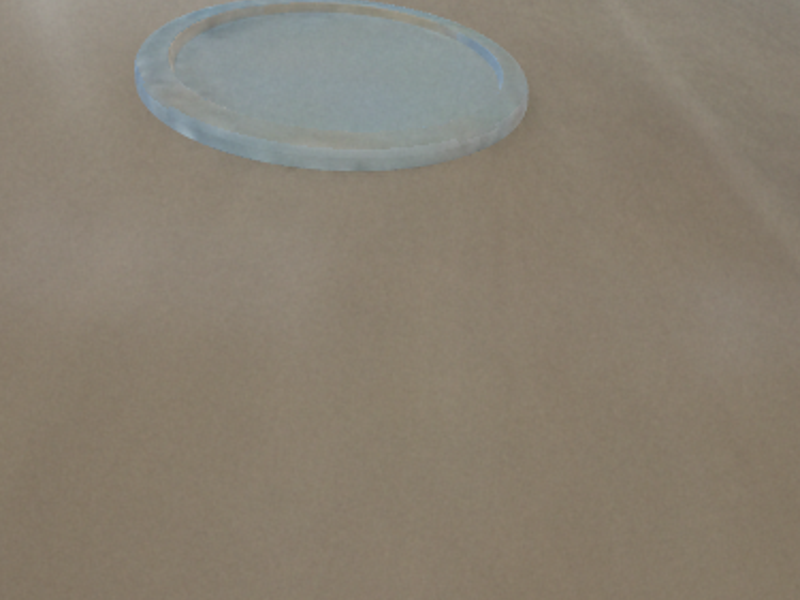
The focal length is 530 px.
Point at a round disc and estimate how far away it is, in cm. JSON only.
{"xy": [378, 97], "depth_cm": 9.8}
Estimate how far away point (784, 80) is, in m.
0.145
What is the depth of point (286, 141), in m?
0.078
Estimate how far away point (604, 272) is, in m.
0.071
